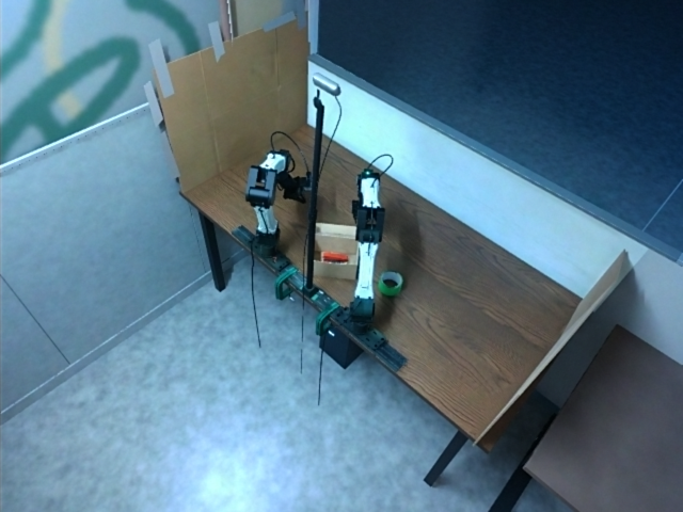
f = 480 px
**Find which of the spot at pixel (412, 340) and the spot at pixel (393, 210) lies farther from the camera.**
the spot at pixel (393, 210)

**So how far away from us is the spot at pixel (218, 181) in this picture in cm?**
228 centimeters

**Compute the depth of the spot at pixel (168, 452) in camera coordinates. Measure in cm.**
220 centimeters

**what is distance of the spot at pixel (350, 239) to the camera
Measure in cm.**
198 centimeters

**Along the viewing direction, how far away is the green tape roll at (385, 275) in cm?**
196 centimeters

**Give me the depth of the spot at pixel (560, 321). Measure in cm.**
191 centimeters

